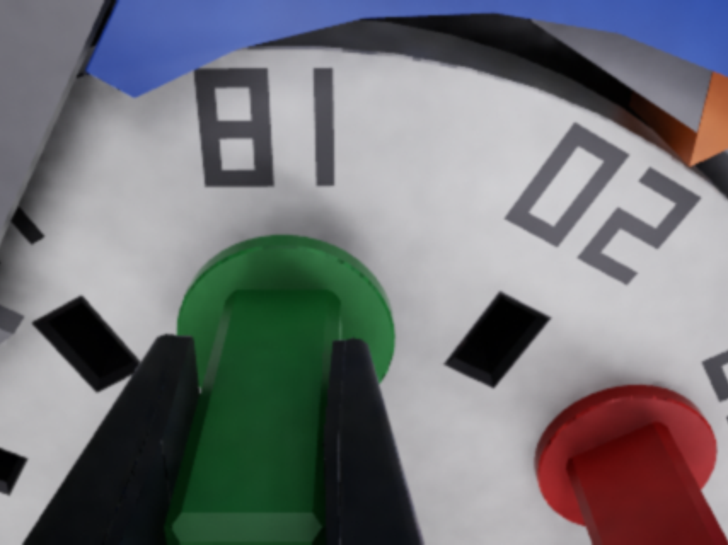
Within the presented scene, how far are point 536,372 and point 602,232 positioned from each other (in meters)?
0.022

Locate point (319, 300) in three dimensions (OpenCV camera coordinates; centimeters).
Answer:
(-0.5, 0.3, 8.8)

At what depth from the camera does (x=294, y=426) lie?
2.77 inches

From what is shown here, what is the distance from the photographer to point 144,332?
0.349 ft

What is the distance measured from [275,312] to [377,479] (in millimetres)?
32

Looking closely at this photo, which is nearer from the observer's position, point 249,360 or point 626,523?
point 249,360

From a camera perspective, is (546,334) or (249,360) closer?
(249,360)

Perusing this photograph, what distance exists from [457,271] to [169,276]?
1.43 inches

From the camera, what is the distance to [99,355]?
11.4 centimetres

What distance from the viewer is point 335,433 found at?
6.3 centimetres

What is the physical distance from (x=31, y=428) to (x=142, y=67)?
6.0 centimetres

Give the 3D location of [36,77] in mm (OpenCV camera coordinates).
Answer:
(-32, -19, 80)

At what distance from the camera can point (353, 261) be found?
0.091 meters

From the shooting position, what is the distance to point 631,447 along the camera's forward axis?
11.0 cm

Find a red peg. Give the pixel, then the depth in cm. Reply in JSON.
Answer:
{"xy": [582, 465], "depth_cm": 11.2}

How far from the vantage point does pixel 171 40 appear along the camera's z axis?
0.078m

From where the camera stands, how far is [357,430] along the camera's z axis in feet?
0.205
